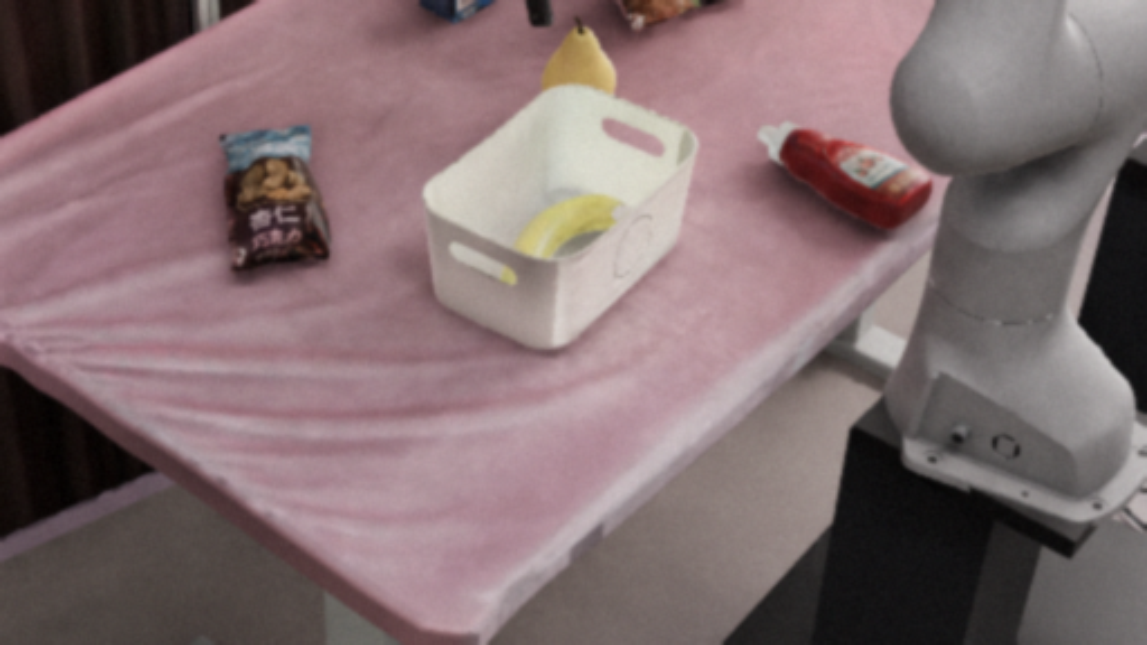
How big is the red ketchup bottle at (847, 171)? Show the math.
Actual size ≈ 14.6 cm
Opposite edges: (784, 140), (920, 208)
Apparent size = sqrt((920 - 784)^2 + (208 - 140)^2) = 152 px
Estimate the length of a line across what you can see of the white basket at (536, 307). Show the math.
Actual size ≈ 26.4 cm
Opposite edges: (449, 308), (658, 114)
Apparent size = sqrt((658 - 449)^2 + (308 - 114)^2) = 285 px
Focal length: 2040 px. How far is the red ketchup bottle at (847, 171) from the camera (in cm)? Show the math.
Depth = focal length * actual size / apparent size = 2040 * 14.6 / 152 = 195.9 cm
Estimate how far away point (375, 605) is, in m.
1.537
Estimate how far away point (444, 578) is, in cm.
154.4
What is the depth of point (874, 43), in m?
2.146
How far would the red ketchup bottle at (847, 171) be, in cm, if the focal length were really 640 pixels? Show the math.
Depth = focal length * actual size / apparent size = 640 * 14.6 / 152 = 61.5 cm
